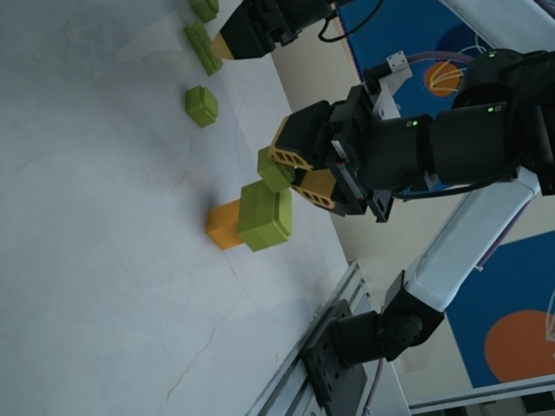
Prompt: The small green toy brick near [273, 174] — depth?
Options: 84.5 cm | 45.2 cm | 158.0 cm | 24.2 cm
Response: 45.2 cm

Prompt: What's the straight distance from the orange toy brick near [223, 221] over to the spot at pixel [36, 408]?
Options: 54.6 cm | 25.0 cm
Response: 25.0 cm

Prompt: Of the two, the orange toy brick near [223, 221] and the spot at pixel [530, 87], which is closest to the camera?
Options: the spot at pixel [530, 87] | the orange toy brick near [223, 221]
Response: the spot at pixel [530, 87]

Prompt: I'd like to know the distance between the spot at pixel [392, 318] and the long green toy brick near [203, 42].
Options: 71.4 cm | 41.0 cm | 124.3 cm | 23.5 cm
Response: 41.0 cm

